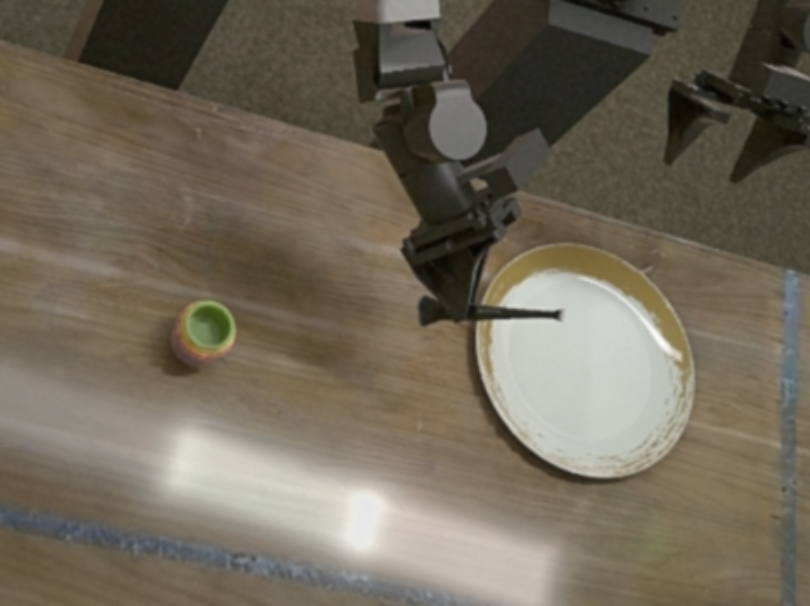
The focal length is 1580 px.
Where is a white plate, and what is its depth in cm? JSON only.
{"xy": [563, 372], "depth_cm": 169.7}
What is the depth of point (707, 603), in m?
1.648
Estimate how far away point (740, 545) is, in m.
1.689
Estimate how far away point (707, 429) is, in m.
1.734
